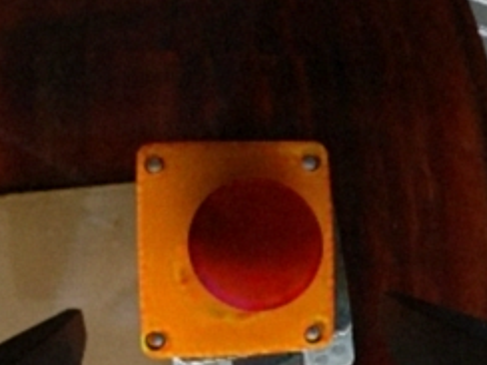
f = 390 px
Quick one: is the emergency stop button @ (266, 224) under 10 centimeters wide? Yes
